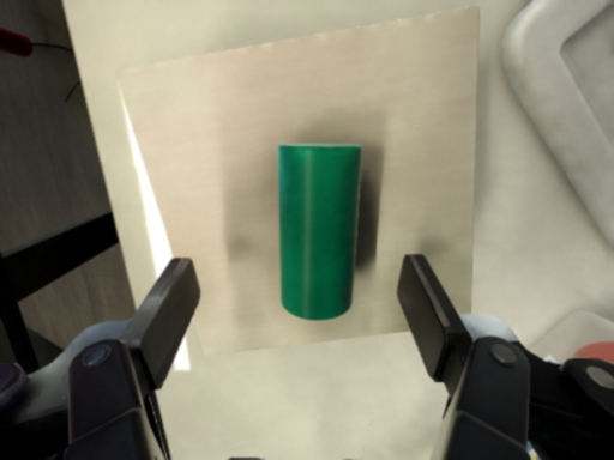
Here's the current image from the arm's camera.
The range from the camera to the green cylinder seen at (x=329, y=200) is 93 millimetres.
In camera coordinates, point (x=55, y=253) has a depth of 393 millimetres.
Of the two, point (x=52, y=222) and point (x=326, y=101), the one nearest the camera is point (x=326, y=101).
Subtracting the depth of point (x=453, y=144) from that of point (x=35, y=20) gives 775 millimetres.
Between point (x=541, y=8) and point (x=355, y=46), the more distant from the lens is point (x=541, y=8).
The real-world distance between the green cylinder seen at (x=329, y=200) and point (x=453, y=144) is approximately 60 millimetres.
